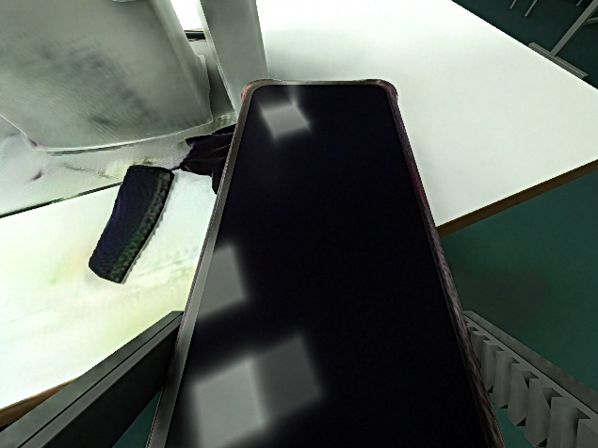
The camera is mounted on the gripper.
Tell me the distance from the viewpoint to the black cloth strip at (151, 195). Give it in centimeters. Estimated at 15.1 centimeters.
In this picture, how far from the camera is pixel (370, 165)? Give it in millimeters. Roughly 88 millimeters from the viewpoint.
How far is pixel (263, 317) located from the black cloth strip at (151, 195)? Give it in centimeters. I get 12.9 centimeters.
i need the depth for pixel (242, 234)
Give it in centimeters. 7.6 centimeters or so.
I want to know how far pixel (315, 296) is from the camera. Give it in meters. Close to 0.064 meters.
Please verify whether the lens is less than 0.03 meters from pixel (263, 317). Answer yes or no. No
